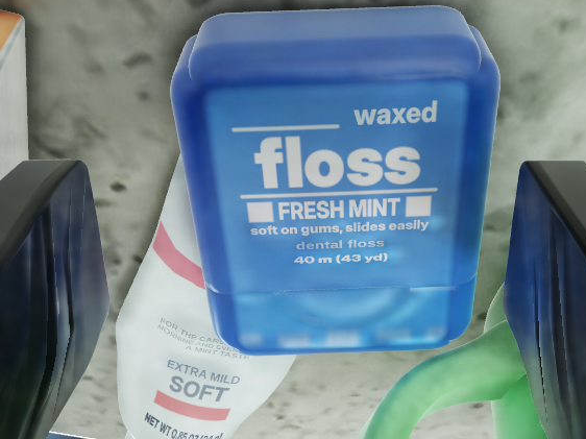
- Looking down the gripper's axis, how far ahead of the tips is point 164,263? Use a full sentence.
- Point 164,263 lies ahead of the gripper tips, along the gripper axis, by 2.5 centimeters.
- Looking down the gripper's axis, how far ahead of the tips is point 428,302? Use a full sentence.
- Point 428,302 lies ahead of the gripper tips, along the gripper axis, by 0.6 centimeters.
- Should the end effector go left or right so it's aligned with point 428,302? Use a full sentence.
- To center on point 428,302, the arm must translate right.
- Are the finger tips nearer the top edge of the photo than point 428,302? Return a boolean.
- True.
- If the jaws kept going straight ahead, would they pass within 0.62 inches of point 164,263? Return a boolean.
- false
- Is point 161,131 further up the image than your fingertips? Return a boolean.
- True.
